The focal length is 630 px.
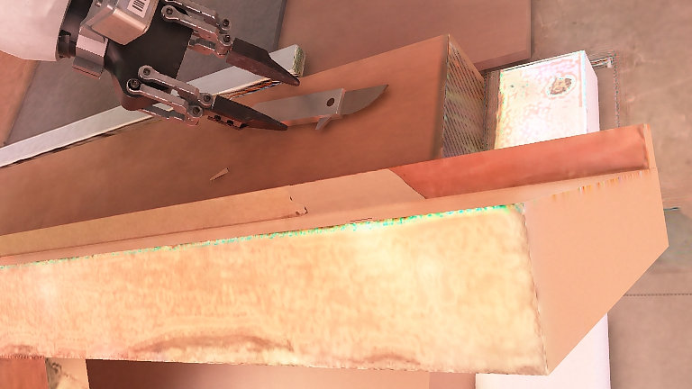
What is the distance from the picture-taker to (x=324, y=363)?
174 mm

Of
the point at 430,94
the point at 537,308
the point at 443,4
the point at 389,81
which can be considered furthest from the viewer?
the point at 443,4

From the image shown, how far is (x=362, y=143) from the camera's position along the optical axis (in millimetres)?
453

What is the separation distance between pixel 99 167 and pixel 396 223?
22.44 inches

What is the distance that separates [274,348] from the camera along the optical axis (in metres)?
0.184

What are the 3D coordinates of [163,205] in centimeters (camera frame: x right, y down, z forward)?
(-16.4, 1.0, 56.3)

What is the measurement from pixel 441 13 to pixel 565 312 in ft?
1.568

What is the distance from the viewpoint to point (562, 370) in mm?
372

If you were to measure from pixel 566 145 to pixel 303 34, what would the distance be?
441mm

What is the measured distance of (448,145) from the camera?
1.371ft

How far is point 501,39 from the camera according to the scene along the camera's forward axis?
1.756 feet

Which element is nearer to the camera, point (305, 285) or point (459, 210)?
point (459, 210)

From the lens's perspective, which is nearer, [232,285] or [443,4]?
[232,285]

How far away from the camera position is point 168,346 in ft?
0.692

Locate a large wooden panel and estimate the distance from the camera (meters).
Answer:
(494, 293), 0.145 meters

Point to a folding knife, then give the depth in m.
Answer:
(341,100), 0.475 m

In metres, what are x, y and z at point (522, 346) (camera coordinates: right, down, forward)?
(0.040, 0.034, 0.142)

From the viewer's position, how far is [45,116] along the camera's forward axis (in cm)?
95.9

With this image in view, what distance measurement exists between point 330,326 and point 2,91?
1083 millimetres
